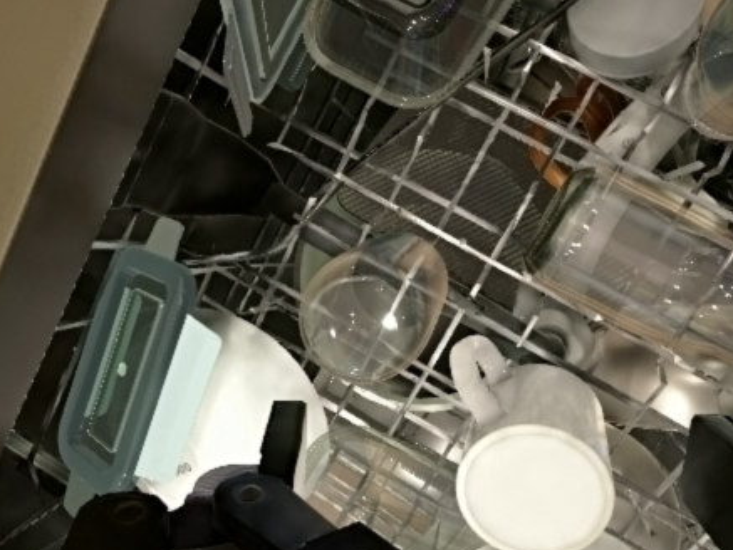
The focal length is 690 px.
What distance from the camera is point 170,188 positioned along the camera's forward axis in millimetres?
440

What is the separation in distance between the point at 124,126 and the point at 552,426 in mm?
255

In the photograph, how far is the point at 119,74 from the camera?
19.2 cm

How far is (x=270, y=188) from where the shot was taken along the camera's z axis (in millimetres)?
488

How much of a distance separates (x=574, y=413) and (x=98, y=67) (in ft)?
0.983

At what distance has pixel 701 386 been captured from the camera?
1.790 feet

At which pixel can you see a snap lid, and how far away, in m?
[106, 433], 0.397 m

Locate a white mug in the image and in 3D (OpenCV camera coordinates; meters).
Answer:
(525, 440), at (0.083, 0.088, 0.360)

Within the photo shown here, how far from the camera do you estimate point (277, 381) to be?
0.418m

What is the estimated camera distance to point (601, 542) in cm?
40.1

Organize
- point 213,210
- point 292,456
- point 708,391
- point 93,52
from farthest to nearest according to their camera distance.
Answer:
point 708,391 → point 213,210 → point 93,52 → point 292,456

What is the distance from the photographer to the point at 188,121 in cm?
41.8

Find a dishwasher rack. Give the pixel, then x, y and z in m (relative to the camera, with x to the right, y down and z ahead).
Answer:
(192, 168), at (-0.113, -0.067, 0.450)

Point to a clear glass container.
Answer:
[379,317]

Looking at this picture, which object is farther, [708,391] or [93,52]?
[708,391]

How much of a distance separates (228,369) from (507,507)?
0.180 m

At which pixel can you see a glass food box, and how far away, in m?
(400, 56), 0.401 m

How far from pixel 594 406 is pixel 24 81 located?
1.152 ft

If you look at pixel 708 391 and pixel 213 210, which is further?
pixel 708 391

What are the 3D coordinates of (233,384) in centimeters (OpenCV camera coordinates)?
(-8.1, 6.7, 40.8)

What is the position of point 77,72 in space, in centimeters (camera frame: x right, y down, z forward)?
(-7.3, -5.0, 17.7)

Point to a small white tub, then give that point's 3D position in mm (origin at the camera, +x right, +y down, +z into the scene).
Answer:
(655, 5), at (159, -147, 418)

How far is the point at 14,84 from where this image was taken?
0.180 metres
